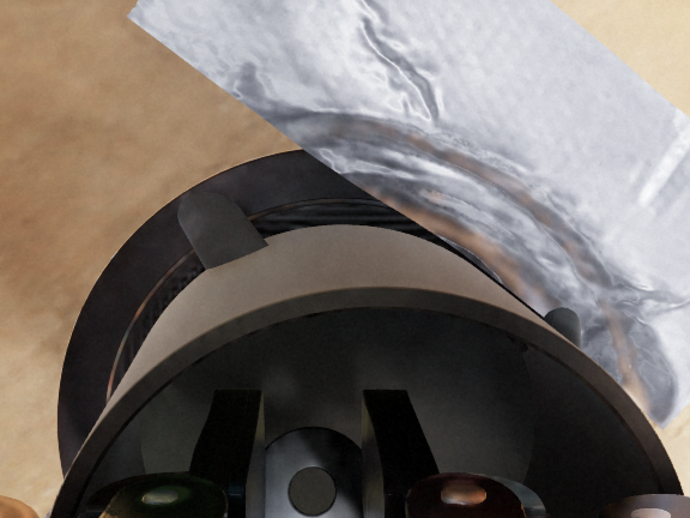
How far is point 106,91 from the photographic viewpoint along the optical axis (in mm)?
167

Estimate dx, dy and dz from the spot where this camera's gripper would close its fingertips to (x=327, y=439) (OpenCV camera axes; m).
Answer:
(0.002, -0.002, 0.001)

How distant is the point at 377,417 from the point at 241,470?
0.077ft

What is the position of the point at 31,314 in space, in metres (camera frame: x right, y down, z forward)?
(-0.059, 0.010, 0.172)

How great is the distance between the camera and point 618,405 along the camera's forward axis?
0.361 feet

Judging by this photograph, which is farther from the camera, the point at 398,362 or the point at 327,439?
the point at 398,362

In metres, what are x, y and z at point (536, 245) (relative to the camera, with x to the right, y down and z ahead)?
(0.035, -0.003, 0.171)

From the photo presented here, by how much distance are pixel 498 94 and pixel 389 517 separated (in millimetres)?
90

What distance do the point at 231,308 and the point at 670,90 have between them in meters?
0.102

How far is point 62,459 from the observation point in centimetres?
17.3

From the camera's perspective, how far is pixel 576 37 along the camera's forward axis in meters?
0.170

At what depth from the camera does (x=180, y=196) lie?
0.168 meters

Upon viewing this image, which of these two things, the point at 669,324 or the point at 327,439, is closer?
the point at 327,439

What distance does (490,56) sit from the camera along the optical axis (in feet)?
0.556

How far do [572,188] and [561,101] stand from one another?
16 millimetres

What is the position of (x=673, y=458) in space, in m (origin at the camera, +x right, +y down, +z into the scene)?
(0.064, 0.039, 0.183)

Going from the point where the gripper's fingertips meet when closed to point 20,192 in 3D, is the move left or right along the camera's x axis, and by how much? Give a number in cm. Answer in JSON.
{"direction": "left", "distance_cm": 5.4}

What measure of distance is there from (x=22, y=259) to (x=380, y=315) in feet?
0.220

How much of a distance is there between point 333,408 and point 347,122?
53 millimetres

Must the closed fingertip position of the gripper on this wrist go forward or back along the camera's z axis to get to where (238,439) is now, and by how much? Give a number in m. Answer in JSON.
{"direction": "back", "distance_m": 0.022}

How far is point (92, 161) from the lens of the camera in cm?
16.9

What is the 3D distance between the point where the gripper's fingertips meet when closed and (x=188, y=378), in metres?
0.037

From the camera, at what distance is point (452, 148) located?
170mm

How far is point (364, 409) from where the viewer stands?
134mm
